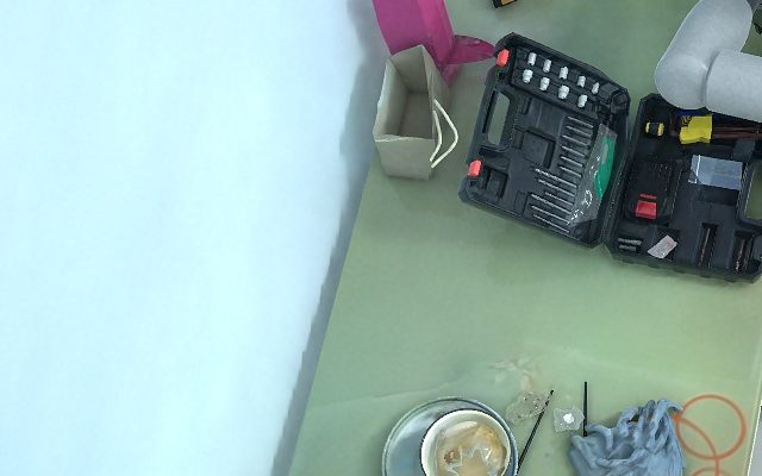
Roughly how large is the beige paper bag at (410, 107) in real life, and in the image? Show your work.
True span ≈ 21.7 cm
Endpoints: (402, 50), (421, 178)
Apparent span = √((421 − 402)² + (178 − 50)²) = 129 px
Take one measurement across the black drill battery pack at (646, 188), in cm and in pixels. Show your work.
True span ≈ 7.6 cm
Endpoints: (628, 185), (676, 195)
Apparent span = √((676 − 628)² + (195 − 185)²) = 49 px
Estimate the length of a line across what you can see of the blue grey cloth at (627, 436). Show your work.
True span ≈ 16.3 cm
Endpoints: (569, 436), (675, 436)
Apparent span = 675 − 569 = 106 px
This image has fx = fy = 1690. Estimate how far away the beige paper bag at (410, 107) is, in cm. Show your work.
Depth = focal length × true span / apparent span = 1690 × 21.7 / 129 = 284.3 cm
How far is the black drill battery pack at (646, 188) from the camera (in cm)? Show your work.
Depth = focal length × true span / apparent span = 1690 × 7.6 / 49 = 262.1 cm
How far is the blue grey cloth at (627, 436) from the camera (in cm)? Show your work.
Depth = focal length × true span / apparent span = 1690 × 16.3 / 106 = 259.9 cm
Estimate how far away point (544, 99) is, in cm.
269.4
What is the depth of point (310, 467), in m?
2.650
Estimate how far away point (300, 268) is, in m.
2.689
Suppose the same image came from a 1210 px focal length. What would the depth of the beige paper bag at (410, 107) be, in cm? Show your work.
Depth = focal length × true span / apparent span = 1210 × 21.7 / 129 = 203.5 cm
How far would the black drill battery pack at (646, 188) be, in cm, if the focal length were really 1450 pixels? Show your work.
Depth = focal length × true span / apparent span = 1450 × 7.6 / 49 = 224.9 cm
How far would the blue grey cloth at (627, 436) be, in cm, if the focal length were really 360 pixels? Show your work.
Depth = focal length × true span / apparent span = 360 × 16.3 / 106 = 55.4 cm
